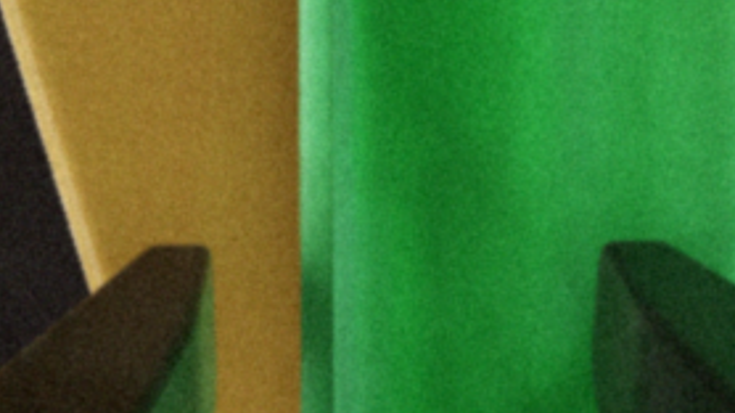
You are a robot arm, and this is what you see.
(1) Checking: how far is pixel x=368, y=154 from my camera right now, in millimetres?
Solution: 120 mm
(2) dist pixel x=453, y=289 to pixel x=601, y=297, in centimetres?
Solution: 2.4 cm
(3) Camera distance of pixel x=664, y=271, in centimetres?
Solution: 10.1 cm
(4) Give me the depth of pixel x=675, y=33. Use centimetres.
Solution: 13.4 cm
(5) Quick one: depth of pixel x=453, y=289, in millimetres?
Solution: 130 mm
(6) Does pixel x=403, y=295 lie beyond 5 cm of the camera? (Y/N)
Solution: Y
